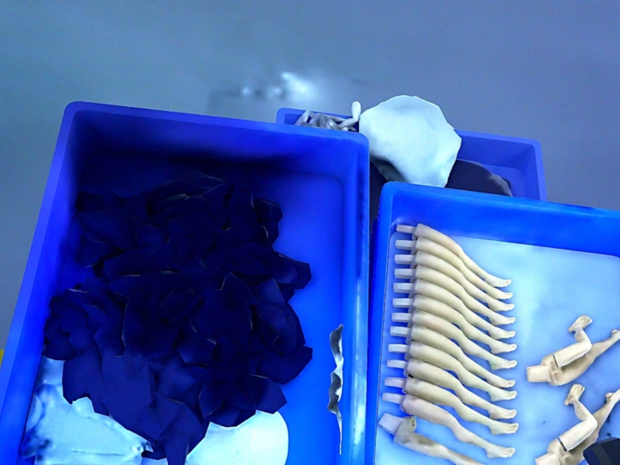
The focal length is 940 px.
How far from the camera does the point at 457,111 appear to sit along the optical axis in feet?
9.03

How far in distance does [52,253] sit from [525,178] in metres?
1.42

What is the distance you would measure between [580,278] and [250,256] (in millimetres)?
577

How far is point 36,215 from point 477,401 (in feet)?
4.54

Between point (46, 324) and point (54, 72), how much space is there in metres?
1.51

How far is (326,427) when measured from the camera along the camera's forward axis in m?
1.28

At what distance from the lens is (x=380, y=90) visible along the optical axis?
2.77 meters

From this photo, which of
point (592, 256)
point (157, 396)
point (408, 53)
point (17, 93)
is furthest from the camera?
point (408, 53)

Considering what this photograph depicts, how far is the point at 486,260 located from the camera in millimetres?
1567

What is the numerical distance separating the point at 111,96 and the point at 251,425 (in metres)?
1.58

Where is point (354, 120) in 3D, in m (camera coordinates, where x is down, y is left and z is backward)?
(-0.277, -0.109, -2.307)

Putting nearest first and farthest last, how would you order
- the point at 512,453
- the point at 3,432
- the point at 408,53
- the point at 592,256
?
the point at 3,432, the point at 512,453, the point at 592,256, the point at 408,53

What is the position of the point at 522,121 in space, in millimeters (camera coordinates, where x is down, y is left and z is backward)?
(-327, -628, -2762)

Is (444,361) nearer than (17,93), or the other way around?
(444,361)

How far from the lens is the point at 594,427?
4.404 ft

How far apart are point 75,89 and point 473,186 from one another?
1.14 meters

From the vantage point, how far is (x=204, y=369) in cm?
126.0

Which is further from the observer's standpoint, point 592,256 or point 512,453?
point 592,256

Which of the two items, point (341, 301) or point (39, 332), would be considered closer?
point (39, 332)

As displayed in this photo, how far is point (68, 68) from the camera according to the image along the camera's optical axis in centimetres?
266.8

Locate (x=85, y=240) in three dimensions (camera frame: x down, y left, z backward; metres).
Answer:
(0.011, 0.327, -1.368)

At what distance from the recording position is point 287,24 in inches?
113.53

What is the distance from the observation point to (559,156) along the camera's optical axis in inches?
106.25
